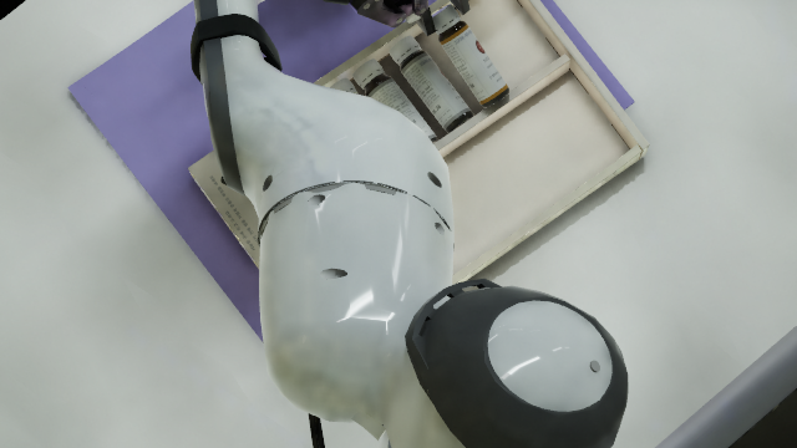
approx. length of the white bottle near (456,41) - 0.06 meters
